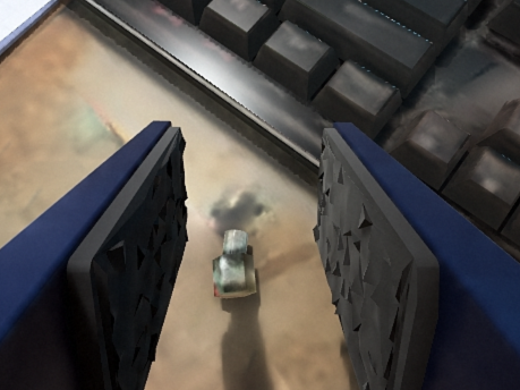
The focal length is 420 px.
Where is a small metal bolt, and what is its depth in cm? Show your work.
Location: (233, 279)
Endpoints: (230, 230), (235, 296)
Span in pixels = sqrt((235 - 230)^2 + (296 - 230)^2) = 66 px
Real span ≈ 1.9 cm
Depth = focal length * real span / span in pixels = 420 * 1.9 / 66 = 12.1 cm
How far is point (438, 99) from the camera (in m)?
0.14
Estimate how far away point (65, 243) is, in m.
0.04
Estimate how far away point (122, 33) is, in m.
0.16
